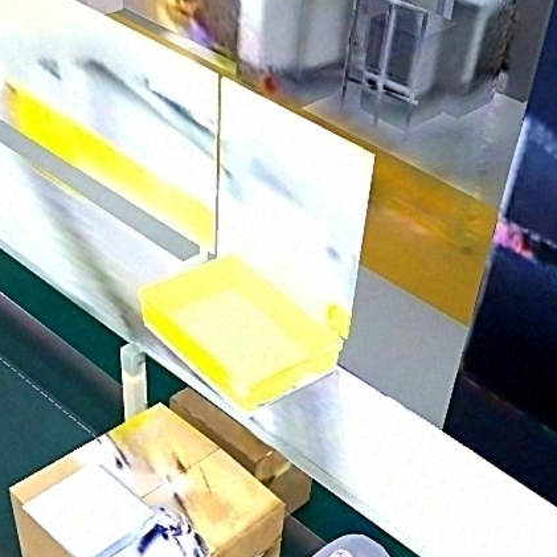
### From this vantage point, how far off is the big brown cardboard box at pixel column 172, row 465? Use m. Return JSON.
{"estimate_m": 2.02}

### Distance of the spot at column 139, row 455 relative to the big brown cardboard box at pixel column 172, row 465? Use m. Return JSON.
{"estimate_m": 0.08}

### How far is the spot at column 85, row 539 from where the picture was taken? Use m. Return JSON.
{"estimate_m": 1.83}

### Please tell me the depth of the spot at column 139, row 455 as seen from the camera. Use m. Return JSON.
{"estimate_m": 2.05}

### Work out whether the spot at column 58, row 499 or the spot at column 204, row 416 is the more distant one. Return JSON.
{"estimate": "spot at column 204, row 416"}

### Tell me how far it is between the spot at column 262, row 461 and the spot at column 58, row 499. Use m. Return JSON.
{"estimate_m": 0.47}

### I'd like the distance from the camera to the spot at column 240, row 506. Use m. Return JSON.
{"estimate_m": 1.95}

